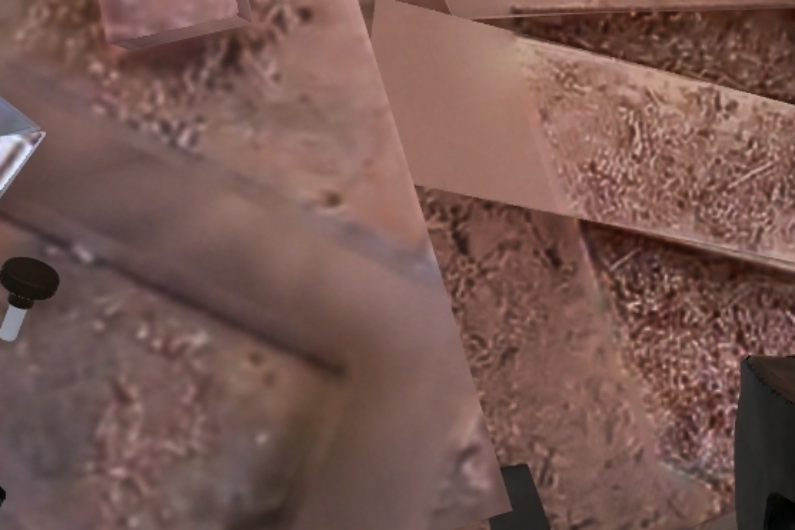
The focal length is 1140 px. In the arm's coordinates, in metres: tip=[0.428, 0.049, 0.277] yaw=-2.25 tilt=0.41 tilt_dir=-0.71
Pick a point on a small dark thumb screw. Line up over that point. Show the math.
Small dark thumb screw: pixel (40, 276)
Where the gripper would land: (414, 271)
Gap right in the picture: about -0.106 m
Gap up in the picture: about -0.001 m
Picture right, in the arm's axes = (cos(yaw), sin(yaw)) = (cos(-2.25), sin(-2.25)) = (-0.628, -0.778)
Picture up, in the arm's axes = (-sin(yaw), cos(yaw)) = (0.778, -0.628)
Move = gap right * picture right + gap up * picture up = -0.106 * (-0.628, -0.778) + (-0.001) * (0.778, -0.628) = (0.066, 0.083) m
Goal = tip + move = (0.428, 0.049) + (0.066, 0.083) = (0.494, 0.132) m
Length of the move = sqrt(0.066^2 + 0.083^2) = 0.106 m
Lined up already (within 0.02 m)? 0.106 >= 0.02, so no
